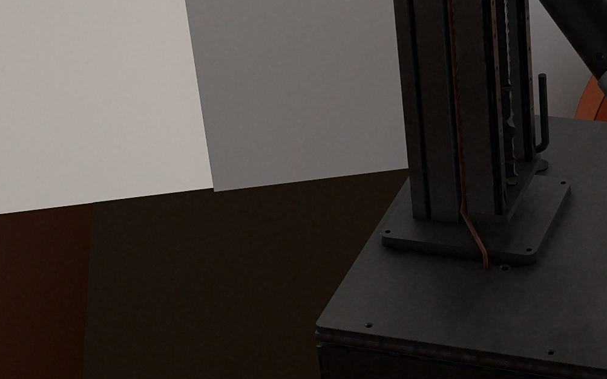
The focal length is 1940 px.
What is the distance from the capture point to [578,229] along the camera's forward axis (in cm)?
227.1

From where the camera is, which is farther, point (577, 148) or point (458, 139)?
point (577, 148)

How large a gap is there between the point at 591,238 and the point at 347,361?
32.7cm

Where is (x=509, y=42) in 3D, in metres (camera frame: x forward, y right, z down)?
(2.229, 0.237, -0.170)

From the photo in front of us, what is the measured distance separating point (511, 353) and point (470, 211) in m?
0.212

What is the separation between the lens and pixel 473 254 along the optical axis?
2239mm

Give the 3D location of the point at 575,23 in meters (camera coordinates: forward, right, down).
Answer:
(1.585, 0.223, -0.136)

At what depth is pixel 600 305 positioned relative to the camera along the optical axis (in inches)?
84.22

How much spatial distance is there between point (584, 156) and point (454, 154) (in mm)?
239

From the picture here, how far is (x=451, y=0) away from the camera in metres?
2.122

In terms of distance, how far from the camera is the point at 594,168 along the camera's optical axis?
2.382 meters

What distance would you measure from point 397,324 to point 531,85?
0.337 m

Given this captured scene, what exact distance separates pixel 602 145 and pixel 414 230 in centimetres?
30.2

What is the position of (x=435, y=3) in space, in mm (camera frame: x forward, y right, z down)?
(2133, 145, -204)

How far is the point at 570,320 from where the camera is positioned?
2121 millimetres

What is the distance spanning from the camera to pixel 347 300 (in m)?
2.198

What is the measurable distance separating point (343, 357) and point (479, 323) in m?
0.158

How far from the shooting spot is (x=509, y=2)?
86.68 inches

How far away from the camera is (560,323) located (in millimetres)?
2120
